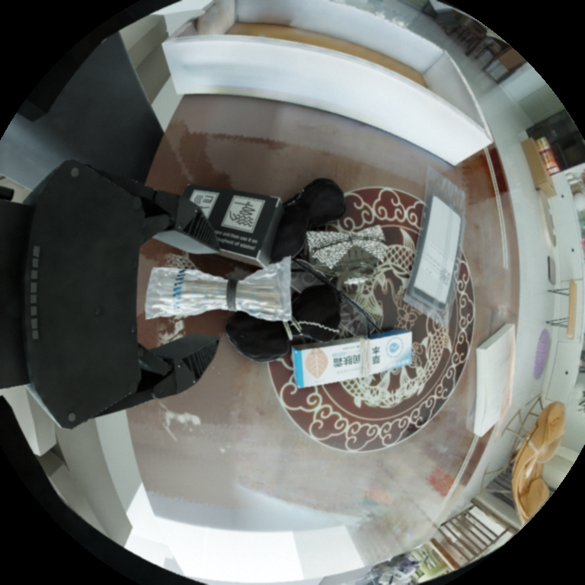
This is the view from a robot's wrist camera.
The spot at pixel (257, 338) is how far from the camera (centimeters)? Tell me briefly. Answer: Depth: 21.0 centimeters.
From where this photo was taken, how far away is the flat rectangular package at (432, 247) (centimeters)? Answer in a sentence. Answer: Its depth is about 27.5 centimeters.
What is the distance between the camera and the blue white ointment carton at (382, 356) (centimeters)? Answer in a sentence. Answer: It's 24.2 centimeters away.
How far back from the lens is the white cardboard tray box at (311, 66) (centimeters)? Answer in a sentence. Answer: I'd say 18.2 centimeters.
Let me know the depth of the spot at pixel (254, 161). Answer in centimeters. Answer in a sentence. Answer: The depth is 24.7 centimeters.
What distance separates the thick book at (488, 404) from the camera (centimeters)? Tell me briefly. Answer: 28.7 centimeters from the camera.
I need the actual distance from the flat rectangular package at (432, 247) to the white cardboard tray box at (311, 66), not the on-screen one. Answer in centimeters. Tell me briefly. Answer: About 29.3 centimeters apart.
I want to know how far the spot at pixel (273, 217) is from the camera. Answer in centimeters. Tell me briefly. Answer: Around 18.6 centimeters.
